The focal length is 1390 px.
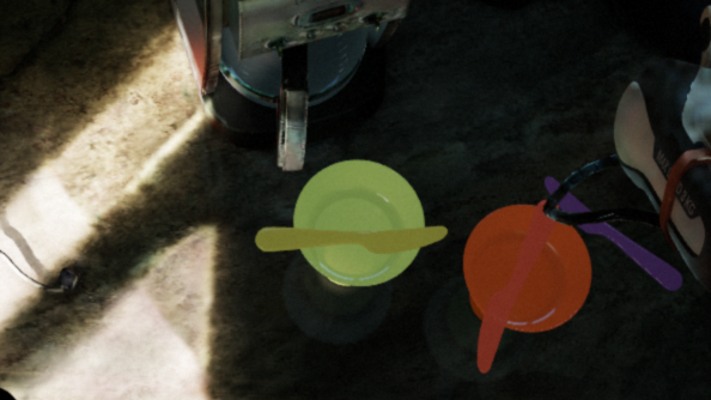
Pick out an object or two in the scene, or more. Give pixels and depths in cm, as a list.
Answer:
- coral red plastic utensil [485,347]: 124.3 cm
- yellow plastic utensil [315,238]: 125.5 cm
- purple plastic utensil [664,274]: 141.5 cm

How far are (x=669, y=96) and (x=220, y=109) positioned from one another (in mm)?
529

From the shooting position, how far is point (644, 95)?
3.397 feet

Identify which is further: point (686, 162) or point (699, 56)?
point (699, 56)

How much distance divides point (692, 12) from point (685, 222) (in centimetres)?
62.2

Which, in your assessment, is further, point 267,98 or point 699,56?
point 699,56

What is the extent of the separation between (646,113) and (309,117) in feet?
1.513

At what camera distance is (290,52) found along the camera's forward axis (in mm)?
1229

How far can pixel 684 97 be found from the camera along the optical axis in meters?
1.022

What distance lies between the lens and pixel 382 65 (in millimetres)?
1432

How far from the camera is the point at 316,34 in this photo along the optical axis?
1196 mm

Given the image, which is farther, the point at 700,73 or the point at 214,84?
the point at 214,84

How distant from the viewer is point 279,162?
1340 millimetres

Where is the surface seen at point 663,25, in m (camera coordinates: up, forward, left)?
(0.187, 1.500, -0.331)

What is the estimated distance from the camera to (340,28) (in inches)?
47.26

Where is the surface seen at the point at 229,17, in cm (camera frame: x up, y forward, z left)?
(15.7, 119.6, 10.8)

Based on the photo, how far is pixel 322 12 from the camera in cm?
116.2

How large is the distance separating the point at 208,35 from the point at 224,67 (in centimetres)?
13.9
